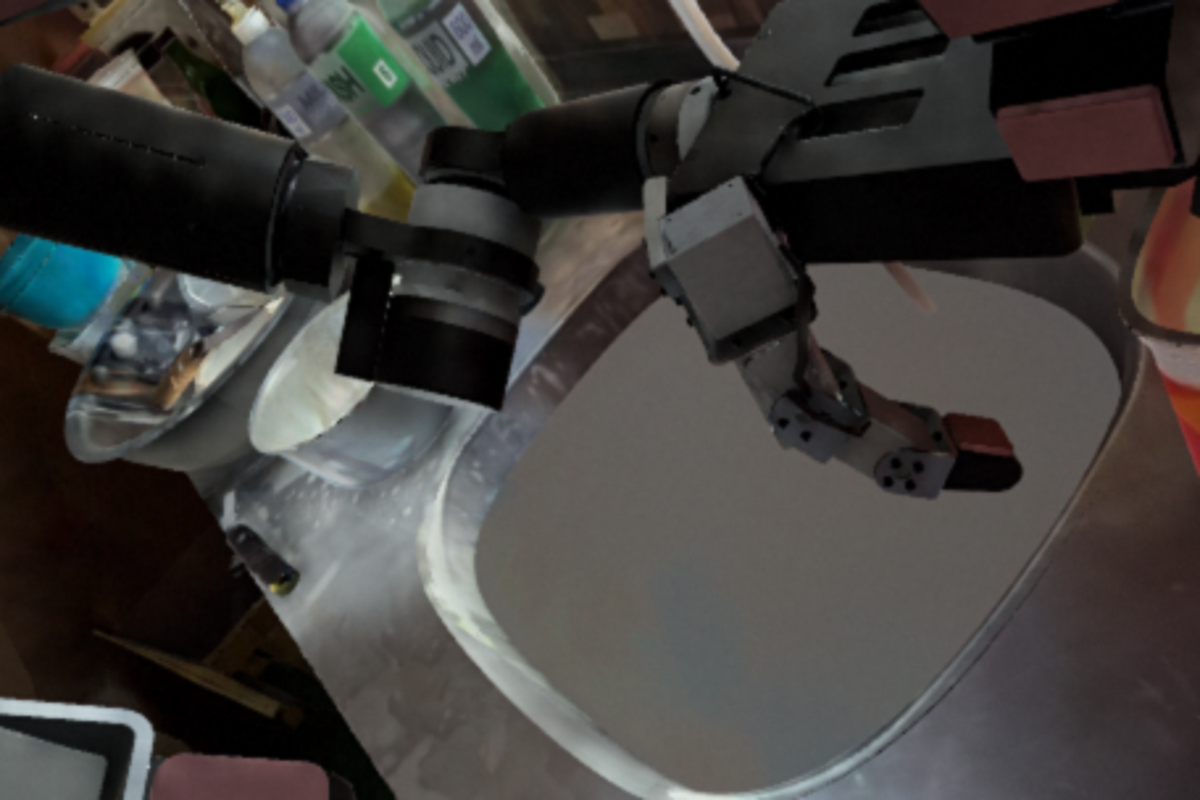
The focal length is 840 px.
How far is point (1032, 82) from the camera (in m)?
0.139
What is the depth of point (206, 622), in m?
1.540
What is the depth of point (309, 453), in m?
0.594
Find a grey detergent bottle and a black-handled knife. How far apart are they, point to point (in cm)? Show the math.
Grey detergent bottle: at (377, 93), depth ≈ 65.9 cm
Black-handled knife: at (256, 551), depth ≈ 65.3 cm
Gap across the image ≈ 37.1 cm
Depth gap = 65.9 − 65.3 = 0.6 cm
Distance = √(gap across the image² + depth gap²) = √(37.1² + 0.6²) = 37.1 cm
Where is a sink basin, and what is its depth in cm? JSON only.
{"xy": [577, 732], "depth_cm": 41.4}
